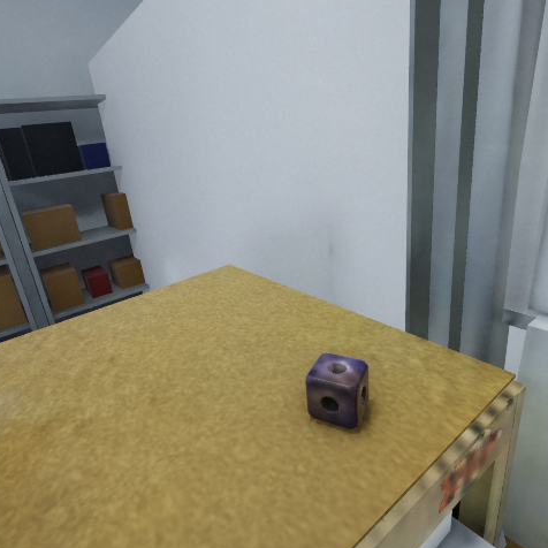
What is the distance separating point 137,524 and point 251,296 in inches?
11.27

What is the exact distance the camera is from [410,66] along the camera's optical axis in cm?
30.3

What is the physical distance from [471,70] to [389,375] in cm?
23.2

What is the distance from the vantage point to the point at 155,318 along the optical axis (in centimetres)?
42.1

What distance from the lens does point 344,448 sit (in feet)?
0.76

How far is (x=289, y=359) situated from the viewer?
0.32 metres

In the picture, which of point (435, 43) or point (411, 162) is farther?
point (411, 162)

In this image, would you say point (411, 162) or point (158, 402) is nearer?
point (158, 402)

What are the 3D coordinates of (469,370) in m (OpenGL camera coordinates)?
(0.147, -0.073, -0.291)

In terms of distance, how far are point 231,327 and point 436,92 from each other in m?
0.28

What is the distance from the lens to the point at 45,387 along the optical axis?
312 mm

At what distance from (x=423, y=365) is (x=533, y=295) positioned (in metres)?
0.11

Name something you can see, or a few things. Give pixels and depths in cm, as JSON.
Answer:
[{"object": "purple block", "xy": [345, 392], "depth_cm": 23.2}]

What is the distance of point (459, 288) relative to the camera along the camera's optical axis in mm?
329

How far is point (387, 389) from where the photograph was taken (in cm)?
27.7

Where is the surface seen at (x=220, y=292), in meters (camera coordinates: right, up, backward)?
(-0.073, -0.025, -0.473)

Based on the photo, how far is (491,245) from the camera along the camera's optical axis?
0.982 feet

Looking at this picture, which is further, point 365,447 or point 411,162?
point 411,162
